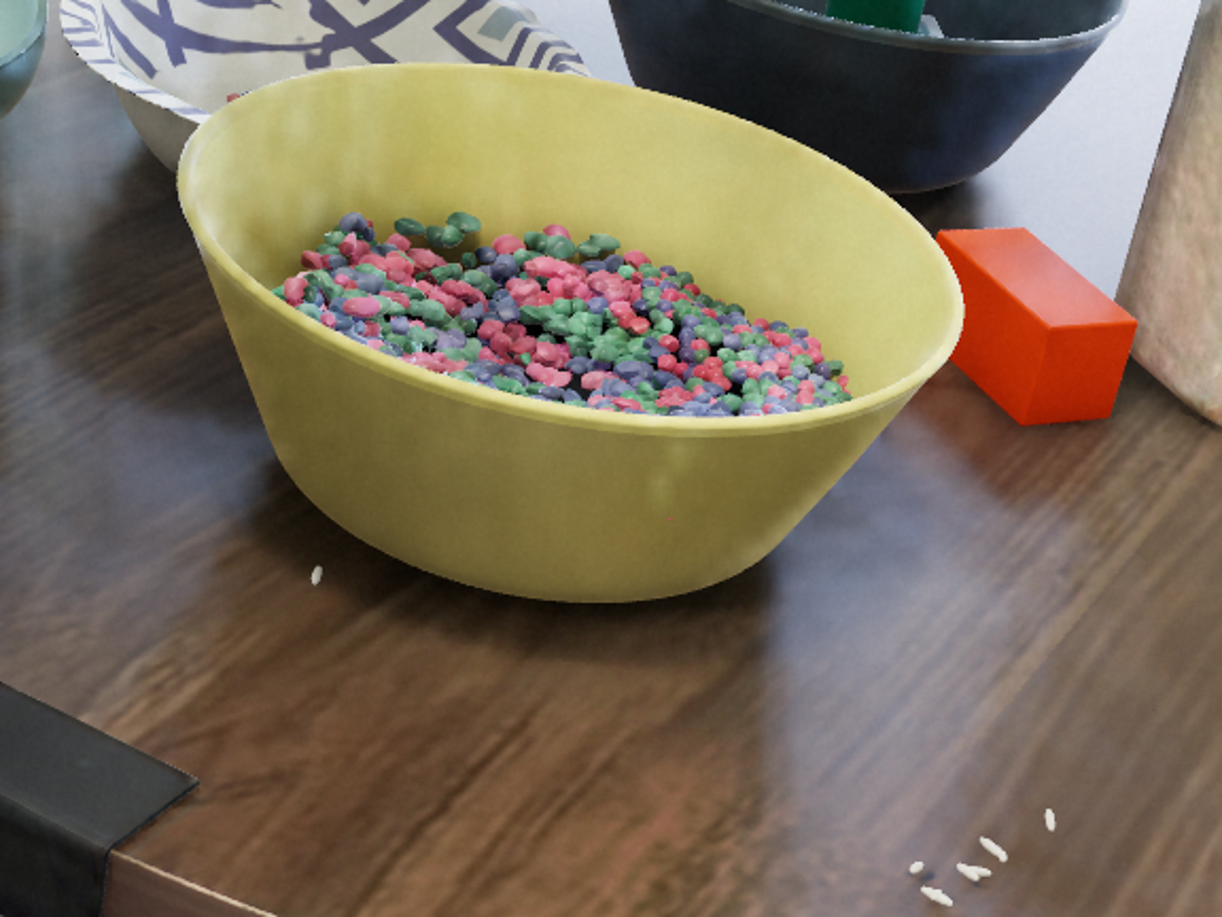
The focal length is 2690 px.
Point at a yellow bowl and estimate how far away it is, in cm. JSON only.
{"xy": [875, 279], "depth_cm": 64.5}
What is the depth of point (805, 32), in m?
0.759
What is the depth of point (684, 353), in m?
0.642
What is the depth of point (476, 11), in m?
0.797
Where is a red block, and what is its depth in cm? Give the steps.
Pixel: (1076, 357)
Edges: (975, 382), (1071, 267)
Size in pixels = sqrt((1071 - 975)^2 + (382 - 267)^2) = 150 px
Physical size ≈ 4.1 cm
Distance from the camera = focal length * physical size / size in pixels = 2690 * 4.1 / 150 = 73.5 cm
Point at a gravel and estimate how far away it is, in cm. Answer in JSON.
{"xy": [565, 291], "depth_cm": 66.1}
